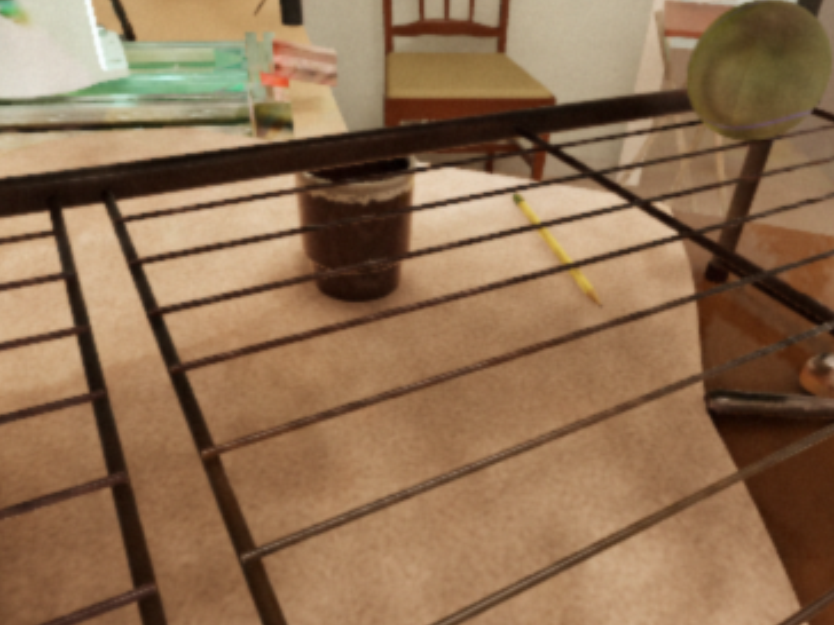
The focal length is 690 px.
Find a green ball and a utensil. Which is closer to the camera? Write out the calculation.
Green ball: pixel (732, 83), depth: about 31.6 cm
Utensil: pixel (732, 399), depth: about 38.2 cm
Depths: 31.6 < 38.2
Closer to the camera: green ball
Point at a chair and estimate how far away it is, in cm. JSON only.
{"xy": [445, 97], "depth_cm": 191.1}
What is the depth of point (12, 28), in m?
0.639
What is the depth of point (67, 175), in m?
0.253
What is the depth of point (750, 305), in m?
0.488
